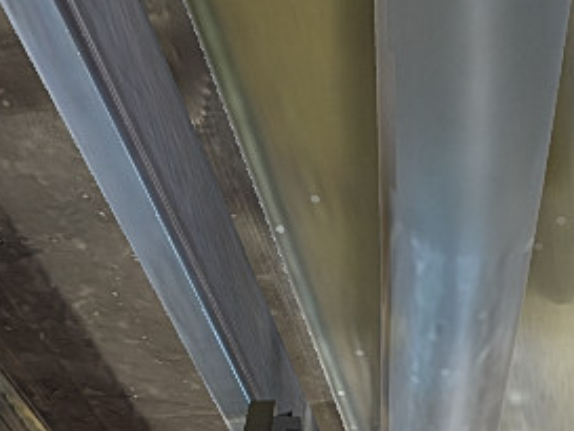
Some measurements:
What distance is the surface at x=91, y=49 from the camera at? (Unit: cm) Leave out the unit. 19.3
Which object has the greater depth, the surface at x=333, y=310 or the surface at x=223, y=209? surface at x=223, y=209
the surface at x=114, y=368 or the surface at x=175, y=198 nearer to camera surface at x=175, y=198
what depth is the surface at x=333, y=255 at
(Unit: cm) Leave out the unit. 12.1
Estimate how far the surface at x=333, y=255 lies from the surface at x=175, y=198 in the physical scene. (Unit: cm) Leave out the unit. 11.3
